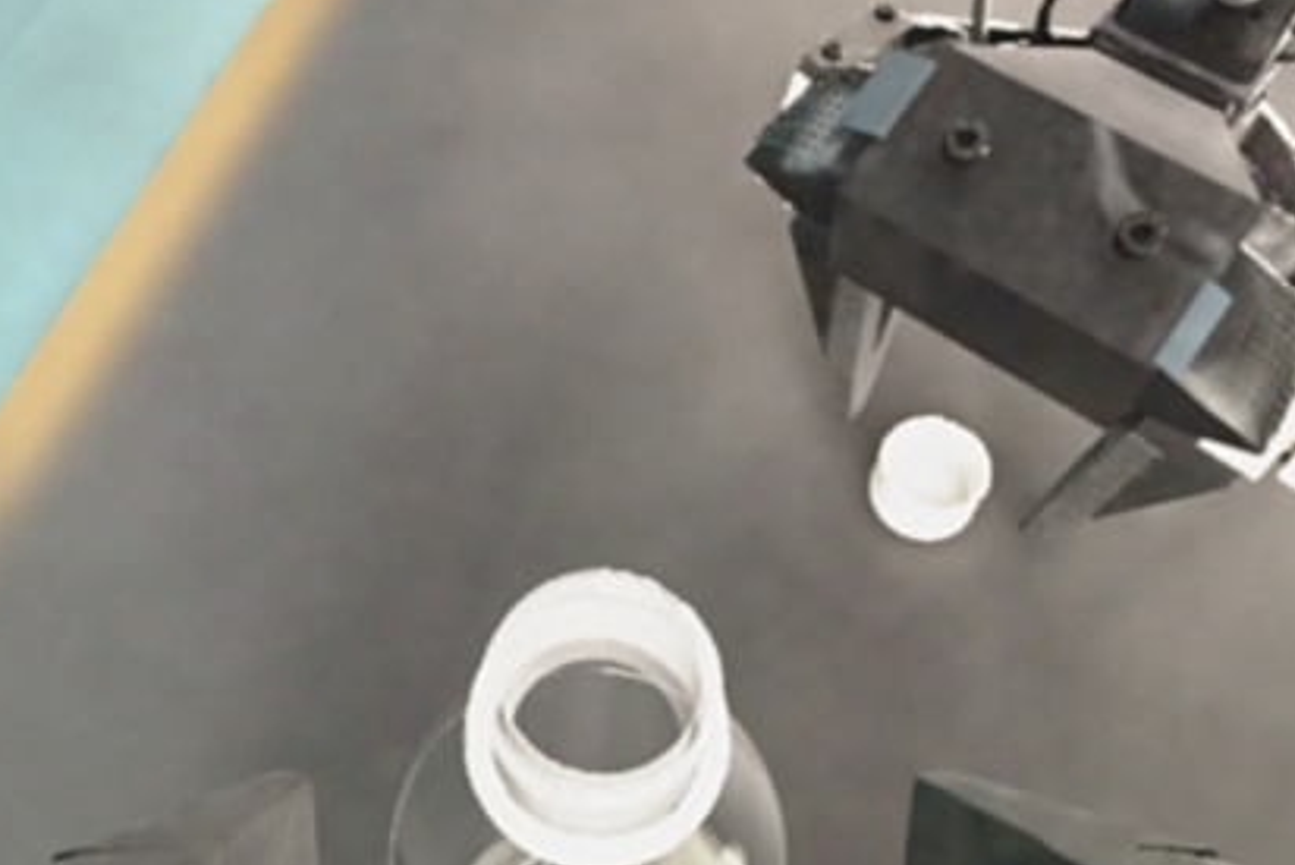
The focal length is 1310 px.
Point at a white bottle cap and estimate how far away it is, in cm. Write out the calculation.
Position in the image: (916, 467)
Endpoints: (894, 528), (961, 427)
Span in the image = √((961 - 894)² + (528 - 427)²) = 121 px
Real span ≈ 3.4 cm
Distance = focal length × real span / span in the image = 1310 × 3.4 / 121 = 36.8 cm
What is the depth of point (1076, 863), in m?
0.095
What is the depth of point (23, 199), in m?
0.388
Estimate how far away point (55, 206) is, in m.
0.399
